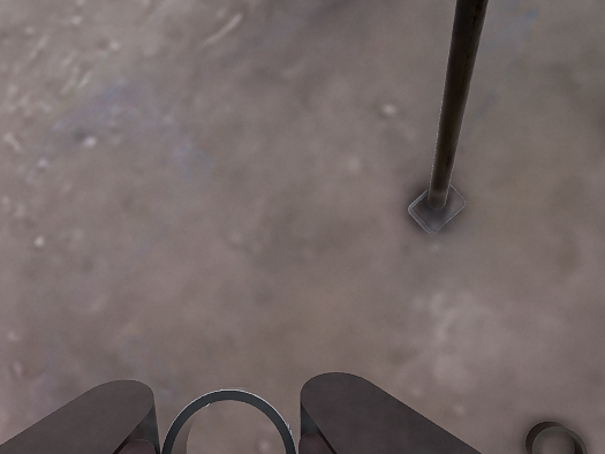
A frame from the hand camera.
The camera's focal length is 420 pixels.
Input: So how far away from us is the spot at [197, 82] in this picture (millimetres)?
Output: 328 millimeters.
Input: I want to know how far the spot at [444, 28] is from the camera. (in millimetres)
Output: The spot at [444, 28] sits about 330 millimeters away.
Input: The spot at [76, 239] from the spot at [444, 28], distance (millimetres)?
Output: That's roughly 325 millimeters.
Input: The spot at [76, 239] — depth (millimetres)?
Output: It's 316 millimeters away.
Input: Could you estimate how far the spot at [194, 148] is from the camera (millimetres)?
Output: Maybe 324 millimeters.
